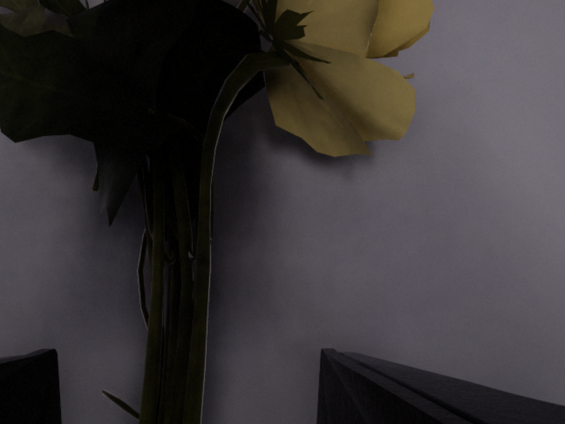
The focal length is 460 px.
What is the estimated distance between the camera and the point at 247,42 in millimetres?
114

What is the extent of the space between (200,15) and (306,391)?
0.090m

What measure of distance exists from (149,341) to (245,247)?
0.142 ft

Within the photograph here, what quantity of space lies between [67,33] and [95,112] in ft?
0.161

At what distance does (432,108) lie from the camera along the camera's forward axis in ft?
0.483

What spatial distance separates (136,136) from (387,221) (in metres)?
0.069

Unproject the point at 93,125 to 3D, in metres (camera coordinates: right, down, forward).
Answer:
(-0.039, -0.018, 0.093)

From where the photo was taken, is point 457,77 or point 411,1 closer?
point 411,1

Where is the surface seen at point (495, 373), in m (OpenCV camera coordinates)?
(0.047, 0.036, 0.104)

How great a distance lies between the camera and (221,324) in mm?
107

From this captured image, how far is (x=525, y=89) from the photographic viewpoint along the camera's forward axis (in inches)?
6.04

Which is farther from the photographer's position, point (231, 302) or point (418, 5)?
point (231, 302)

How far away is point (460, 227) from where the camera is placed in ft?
0.407

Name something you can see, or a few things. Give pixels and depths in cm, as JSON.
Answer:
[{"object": "yellow flowers", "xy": [181, 72], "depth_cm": 10.6}]

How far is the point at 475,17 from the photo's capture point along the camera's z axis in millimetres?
173

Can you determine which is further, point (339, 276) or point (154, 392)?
point (339, 276)

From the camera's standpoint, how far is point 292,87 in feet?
0.358

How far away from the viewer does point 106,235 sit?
118 millimetres
